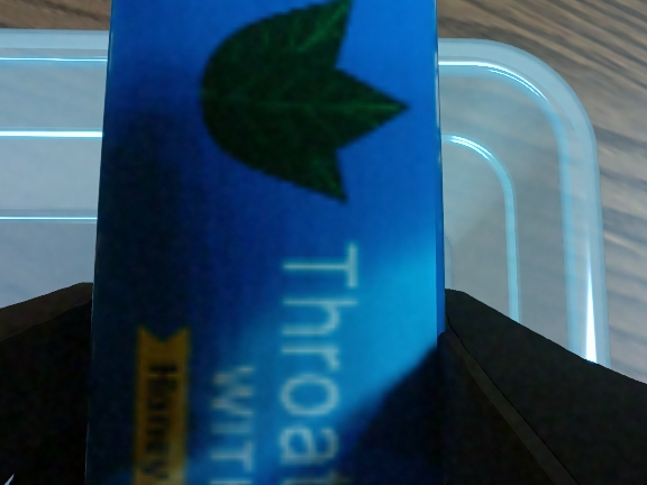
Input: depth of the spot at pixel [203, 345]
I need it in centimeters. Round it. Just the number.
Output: 7
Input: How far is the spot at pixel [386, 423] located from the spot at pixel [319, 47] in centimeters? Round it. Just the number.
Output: 3
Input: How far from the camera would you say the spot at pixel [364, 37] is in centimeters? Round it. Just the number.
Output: 7
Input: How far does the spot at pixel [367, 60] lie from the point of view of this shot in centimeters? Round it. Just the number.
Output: 7
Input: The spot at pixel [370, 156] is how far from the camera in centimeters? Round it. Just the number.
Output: 7
